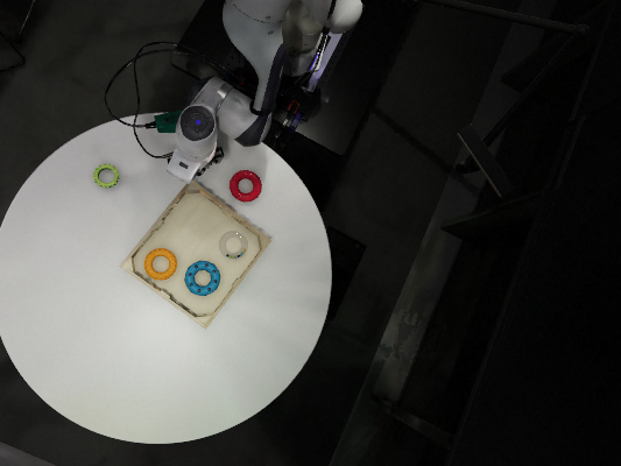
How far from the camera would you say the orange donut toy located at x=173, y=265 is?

1.28 m

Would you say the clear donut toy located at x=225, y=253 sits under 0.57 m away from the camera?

No

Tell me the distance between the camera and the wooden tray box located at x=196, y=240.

1.33 m

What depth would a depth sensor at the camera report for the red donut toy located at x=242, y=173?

1.36 m

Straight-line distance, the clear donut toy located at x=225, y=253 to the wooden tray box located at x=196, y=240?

0.09 m

